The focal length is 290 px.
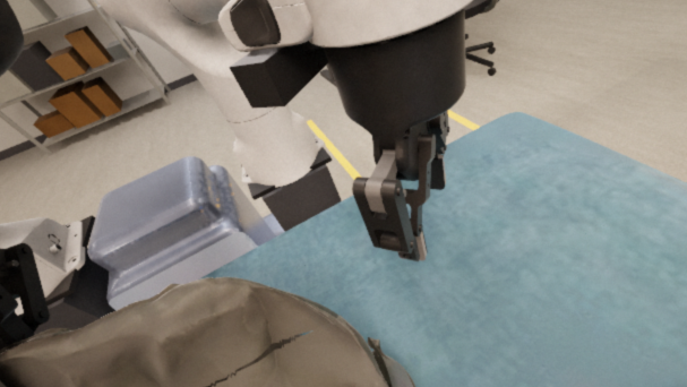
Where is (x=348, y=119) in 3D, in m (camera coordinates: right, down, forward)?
(0.044, -0.552, 2.116)

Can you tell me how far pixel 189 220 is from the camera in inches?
23.17

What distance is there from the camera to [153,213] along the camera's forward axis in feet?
1.900

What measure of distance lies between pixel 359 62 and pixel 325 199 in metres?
0.510

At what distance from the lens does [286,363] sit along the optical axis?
0.771 ft

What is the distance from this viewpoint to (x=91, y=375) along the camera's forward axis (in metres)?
0.198

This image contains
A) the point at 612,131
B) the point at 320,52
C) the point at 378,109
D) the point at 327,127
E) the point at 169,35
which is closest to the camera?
the point at 378,109

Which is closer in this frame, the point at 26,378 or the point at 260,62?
the point at 260,62

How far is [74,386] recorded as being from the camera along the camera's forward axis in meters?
0.193

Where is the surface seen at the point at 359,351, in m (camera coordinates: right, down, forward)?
(0.012, 0.110, 0.208)

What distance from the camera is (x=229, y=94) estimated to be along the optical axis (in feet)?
1.498

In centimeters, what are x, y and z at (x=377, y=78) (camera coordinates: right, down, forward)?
(1.7, -5.5, 13.6)

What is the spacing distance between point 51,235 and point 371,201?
0.715 metres

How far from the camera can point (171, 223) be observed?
57.8 centimetres

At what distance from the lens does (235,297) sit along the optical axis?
227mm

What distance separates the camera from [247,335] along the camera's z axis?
9.14 inches

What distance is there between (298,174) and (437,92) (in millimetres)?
451

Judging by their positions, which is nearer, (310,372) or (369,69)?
(369,69)

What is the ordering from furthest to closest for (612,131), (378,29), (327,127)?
(327,127) > (612,131) > (378,29)

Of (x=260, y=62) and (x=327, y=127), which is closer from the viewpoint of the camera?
(x=260, y=62)

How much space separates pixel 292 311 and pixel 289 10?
204mm

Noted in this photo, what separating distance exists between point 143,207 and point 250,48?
0.565 metres
